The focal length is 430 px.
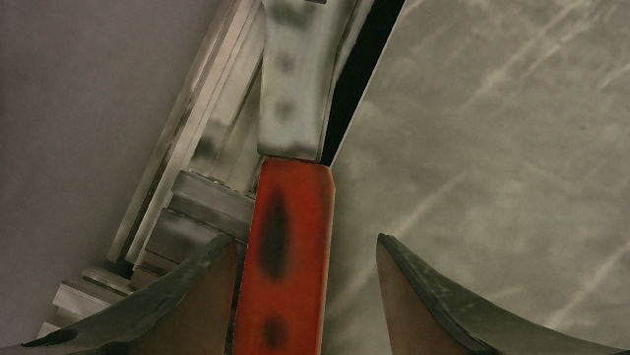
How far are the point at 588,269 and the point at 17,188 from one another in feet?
0.726

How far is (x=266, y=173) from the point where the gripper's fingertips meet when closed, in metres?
0.045

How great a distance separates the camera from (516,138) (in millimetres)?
188

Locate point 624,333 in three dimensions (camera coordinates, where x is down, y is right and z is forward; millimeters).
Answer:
(70, 139, 195)

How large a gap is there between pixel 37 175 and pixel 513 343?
135 millimetres

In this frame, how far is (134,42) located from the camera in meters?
0.154

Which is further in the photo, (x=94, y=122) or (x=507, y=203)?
(x=507, y=203)

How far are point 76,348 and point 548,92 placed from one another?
193mm

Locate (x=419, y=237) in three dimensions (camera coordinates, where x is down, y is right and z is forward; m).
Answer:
(0.026, 0.046, 0.189)

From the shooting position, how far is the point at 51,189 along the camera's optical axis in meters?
0.144

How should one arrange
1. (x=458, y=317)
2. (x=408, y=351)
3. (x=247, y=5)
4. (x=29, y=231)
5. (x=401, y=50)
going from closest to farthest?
1. (x=458, y=317)
2. (x=408, y=351)
3. (x=29, y=231)
4. (x=401, y=50)
5. (x=247, y=5)

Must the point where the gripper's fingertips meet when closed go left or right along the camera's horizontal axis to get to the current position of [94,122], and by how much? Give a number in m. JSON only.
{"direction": "left", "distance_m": 0.074}

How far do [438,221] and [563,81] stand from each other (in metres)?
0.080

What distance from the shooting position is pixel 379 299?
191 mm

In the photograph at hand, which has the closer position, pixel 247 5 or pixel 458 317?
pixel 458 317

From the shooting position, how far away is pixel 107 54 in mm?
141

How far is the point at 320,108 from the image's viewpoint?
0.177 m

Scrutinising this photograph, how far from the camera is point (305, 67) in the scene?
7.07 inches

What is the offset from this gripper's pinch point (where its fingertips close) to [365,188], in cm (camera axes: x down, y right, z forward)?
(-1.3, 2.5, 4.5)

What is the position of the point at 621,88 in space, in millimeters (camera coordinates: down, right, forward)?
(-39, 133, 188)

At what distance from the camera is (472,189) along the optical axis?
0.189m

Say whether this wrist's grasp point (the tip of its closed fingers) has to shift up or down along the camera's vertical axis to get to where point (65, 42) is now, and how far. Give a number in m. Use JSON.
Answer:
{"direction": "up", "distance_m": 0.054}

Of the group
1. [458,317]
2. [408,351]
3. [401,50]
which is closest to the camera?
[458,317]

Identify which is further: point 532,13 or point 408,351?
point 532,13

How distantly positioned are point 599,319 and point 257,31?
0.661 feet

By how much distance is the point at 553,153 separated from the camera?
18.9 centimetres

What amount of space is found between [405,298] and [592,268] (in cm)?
13.3
